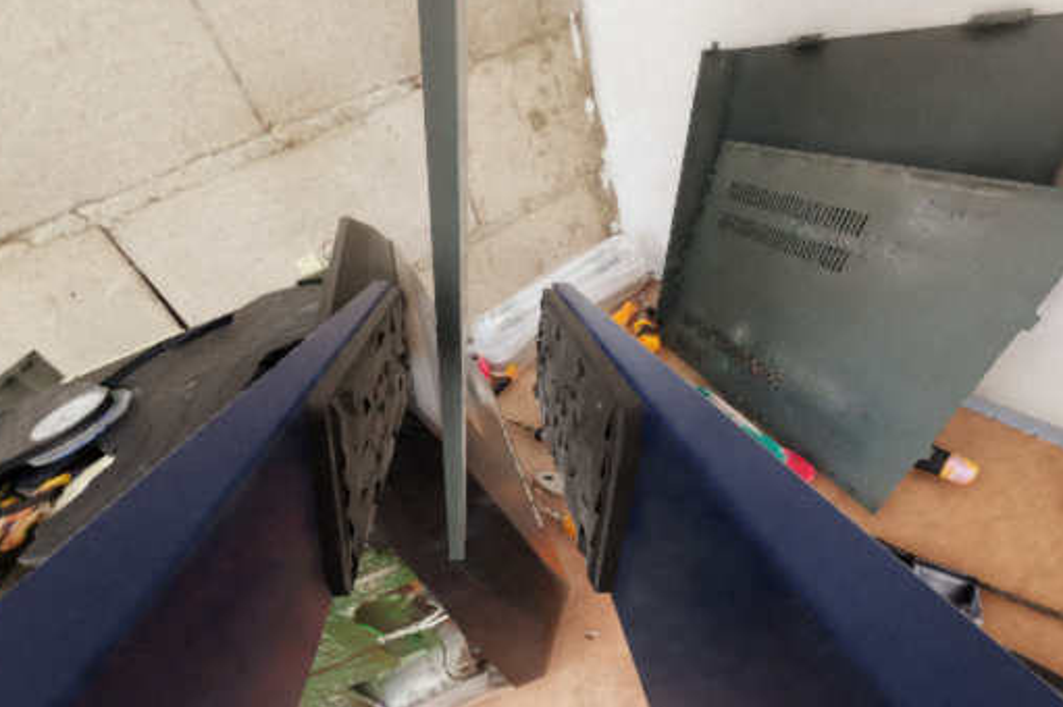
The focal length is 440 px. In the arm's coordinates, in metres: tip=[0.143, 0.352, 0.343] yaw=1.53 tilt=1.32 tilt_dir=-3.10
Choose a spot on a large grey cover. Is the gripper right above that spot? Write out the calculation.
Large grey cover: at (1020, 80)
Where the gripper would land: below the image
Gap right in the image ≈ 0.350 m
Gap up in the image ≈ 0.249 m
Image right, in the arm's axes = (cos(yaw), sin(yaw)) = (cos(1.53), sin(1.53)) = (0.041, 0.999)
Image up, in the arm's axes = (-sin(yaw), cos(yaw)) = (-0.999, 0.041)
Move = gap right * image right + gap up * image up = 0.350 * (0.041, 0.999) + 0.249 * (-0.999, 0.041) = (-0.234, 0.360) m
New position = tip + move = (0.143, 0.352) + (-0.234, 0.360) = (-0.091, 0.712) m
Distance to move = sqrt((-0.234)^2 + 0.360^2) = 0.429 m
Lined up (within 0.02 m)? 0.429 >= 0.02, so no
